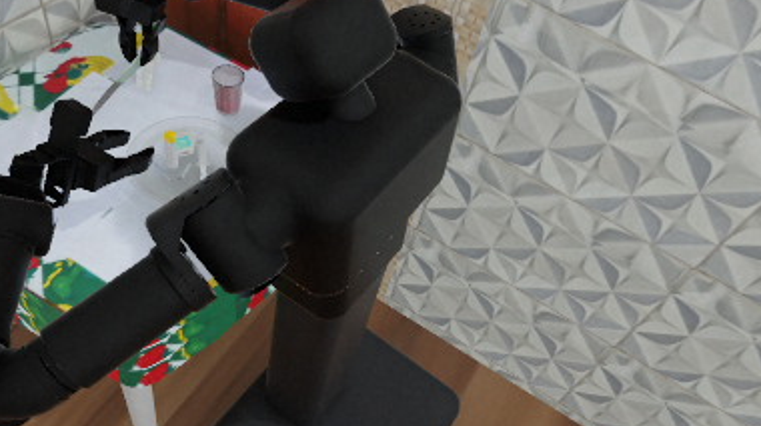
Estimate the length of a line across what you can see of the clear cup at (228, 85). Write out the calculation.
Actual size ~ 11.1 cm
Endpoints: (228, 64), (228, 116)
Apparent size = 116 - 64 = 52 px
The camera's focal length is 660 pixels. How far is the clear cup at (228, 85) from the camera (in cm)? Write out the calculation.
Depth = focal length * actual size / apparent size = 660 * 11.1 / 52 = 140.9 cm
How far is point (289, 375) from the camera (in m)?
1.361
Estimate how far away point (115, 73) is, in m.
1.470
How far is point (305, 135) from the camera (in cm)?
83.8
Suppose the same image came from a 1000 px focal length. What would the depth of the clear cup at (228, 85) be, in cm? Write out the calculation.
Depth = focal length * actual size / apparent size = 1000 * 11.1 / 52 = 213.5 cm
